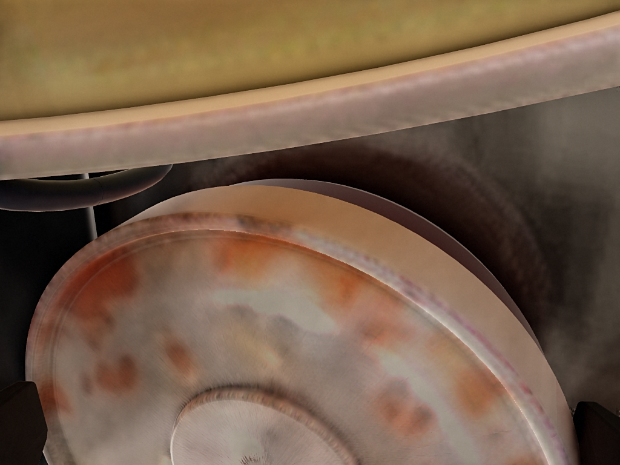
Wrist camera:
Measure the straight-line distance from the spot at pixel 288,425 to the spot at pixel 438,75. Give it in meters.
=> About 0.081 meters.
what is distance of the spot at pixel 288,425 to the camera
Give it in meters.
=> About 0.109 meters.
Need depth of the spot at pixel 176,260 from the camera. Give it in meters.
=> About 0.106 meters.
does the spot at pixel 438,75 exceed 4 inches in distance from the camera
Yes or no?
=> No.
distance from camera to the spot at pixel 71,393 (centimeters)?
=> About 13.3 centimeters.
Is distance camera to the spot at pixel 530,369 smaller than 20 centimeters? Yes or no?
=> Yes.
